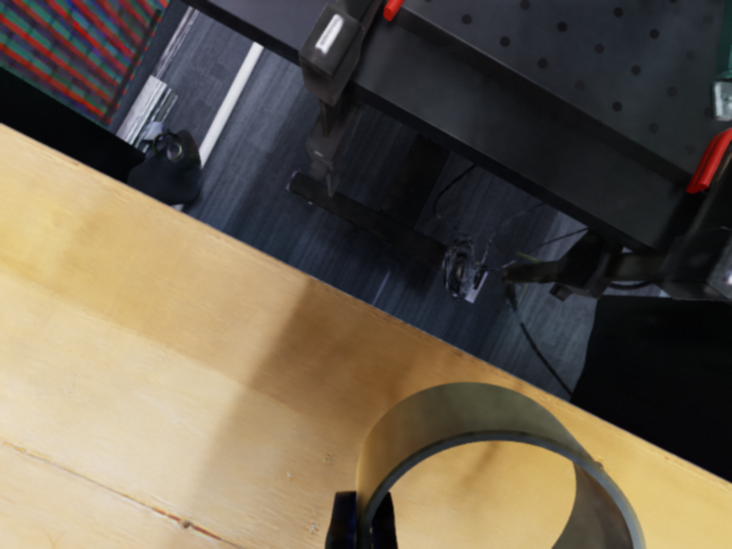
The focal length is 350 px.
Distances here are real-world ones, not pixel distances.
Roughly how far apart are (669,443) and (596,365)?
11.76 inches

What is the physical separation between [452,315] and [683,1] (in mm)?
906

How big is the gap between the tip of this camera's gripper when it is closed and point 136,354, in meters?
0.141

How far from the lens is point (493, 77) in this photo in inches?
8.41

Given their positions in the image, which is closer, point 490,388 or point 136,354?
point 490,388

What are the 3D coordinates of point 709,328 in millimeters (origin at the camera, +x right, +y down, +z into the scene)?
(728, 114, 745)

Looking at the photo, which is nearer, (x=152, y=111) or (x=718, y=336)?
(x=718, y=336)

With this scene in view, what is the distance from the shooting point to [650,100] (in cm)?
20.8

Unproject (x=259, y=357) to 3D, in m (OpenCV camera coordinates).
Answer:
(-0.057, 0.044, 0.187)

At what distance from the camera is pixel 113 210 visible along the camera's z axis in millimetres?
185

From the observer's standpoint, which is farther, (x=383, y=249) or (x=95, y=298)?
(x=383, y=249)

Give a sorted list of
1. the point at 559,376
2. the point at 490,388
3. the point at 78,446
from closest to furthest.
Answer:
the point at 490,388 → the point at 78,446 → the point at 559,376

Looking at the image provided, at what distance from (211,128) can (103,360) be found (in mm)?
995

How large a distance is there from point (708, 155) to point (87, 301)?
35.4 centimetres

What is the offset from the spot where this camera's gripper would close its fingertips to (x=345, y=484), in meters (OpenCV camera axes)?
(-0.010, 0.031, 0.071)

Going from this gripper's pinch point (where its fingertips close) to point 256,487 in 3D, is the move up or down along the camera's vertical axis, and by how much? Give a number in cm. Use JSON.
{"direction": "down", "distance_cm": 3.1}

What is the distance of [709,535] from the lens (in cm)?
20.0

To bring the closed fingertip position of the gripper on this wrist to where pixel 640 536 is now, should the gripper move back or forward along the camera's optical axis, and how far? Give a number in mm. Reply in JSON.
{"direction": "back", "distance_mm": 21}

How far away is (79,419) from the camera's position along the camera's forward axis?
7.12 inches

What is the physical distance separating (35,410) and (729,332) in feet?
3.420

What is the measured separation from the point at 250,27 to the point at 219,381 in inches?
8.12

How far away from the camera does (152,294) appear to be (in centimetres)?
18.5

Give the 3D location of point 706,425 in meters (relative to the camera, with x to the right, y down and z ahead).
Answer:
(0.680, 0.302, 0.702)

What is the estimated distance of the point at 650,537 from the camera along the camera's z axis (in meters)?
0.197

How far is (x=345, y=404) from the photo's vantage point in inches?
7.45

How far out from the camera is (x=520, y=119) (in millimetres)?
216

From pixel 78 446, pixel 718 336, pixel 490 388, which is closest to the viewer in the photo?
pixel 490 388
